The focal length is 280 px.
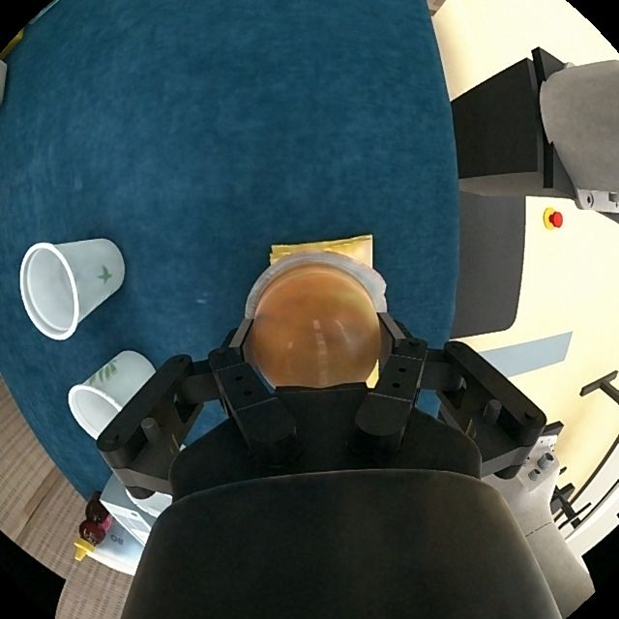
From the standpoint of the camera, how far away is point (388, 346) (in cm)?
12.5

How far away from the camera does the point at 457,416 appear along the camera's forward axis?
0.09 meters

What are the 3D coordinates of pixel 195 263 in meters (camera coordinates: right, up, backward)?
(-0.093, 0.038, -0.212)

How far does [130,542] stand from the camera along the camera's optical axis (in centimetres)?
31.6

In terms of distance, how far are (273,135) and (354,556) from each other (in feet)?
0.74

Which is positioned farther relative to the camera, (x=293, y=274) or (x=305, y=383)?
(x=293, y=274)

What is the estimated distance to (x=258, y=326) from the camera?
0.13m

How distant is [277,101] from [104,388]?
0.26 meters

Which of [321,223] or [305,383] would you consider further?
[321,223]

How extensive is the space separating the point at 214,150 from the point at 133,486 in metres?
0.21

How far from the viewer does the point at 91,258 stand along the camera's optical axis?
6.27 inches

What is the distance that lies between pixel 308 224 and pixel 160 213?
4.85 inches

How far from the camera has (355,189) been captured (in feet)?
0.64

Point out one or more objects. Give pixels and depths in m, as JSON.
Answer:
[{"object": "orange jelly cup", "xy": [321, 292], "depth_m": 0.125}, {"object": "white cup", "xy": [47, 294], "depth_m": 0.158}]

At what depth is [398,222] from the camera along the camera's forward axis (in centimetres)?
20.4

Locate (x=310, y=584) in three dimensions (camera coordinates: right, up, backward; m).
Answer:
(0.000, -0.024, -0.016)

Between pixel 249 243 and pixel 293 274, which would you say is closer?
pixel 293 274

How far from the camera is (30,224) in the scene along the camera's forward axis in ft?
0.61
